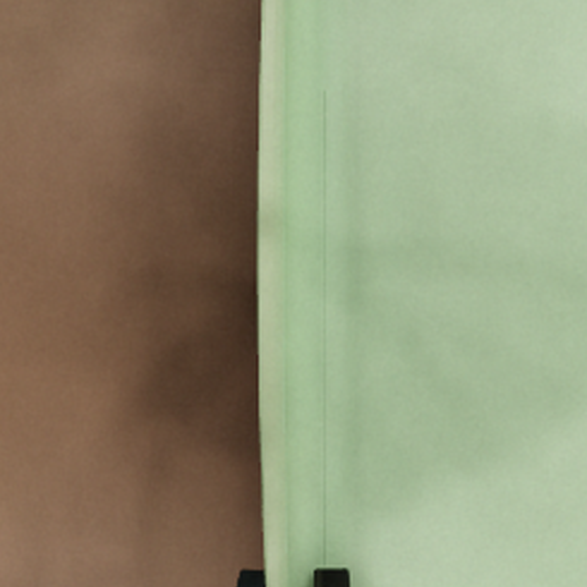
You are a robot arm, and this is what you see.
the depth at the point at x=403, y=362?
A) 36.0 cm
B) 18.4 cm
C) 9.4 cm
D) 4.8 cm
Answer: C) 9.4 cm
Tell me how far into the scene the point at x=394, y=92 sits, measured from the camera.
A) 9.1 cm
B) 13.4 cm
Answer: A) 9.1 cm
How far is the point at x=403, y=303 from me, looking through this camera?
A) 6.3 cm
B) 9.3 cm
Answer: B) 9.3 cm
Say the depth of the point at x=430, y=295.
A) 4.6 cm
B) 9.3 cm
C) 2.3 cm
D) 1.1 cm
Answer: B) 9.3 cm
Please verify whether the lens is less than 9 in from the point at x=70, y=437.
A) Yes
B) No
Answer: A) Yes
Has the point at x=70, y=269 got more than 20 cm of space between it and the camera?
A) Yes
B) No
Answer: B) No
